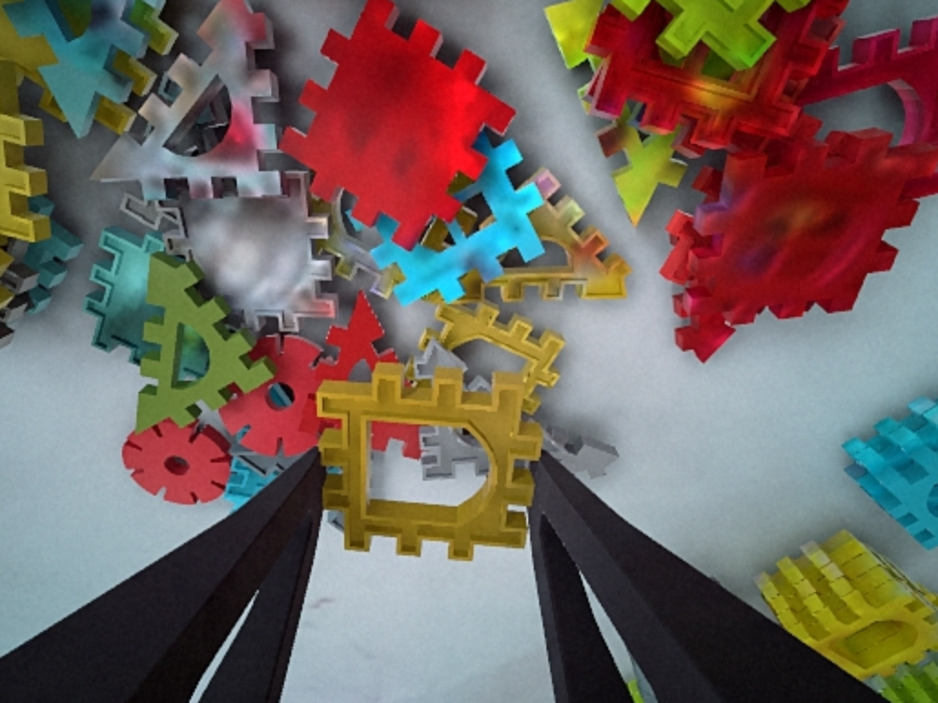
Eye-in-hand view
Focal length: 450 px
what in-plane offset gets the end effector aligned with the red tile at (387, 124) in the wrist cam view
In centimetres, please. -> 1.1 centimetres left and 7.6 centimetres up.
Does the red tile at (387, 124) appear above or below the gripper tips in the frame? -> Above.
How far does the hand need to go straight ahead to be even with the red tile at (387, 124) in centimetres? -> 4.4 centimetres.
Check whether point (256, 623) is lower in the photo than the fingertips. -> Yes.
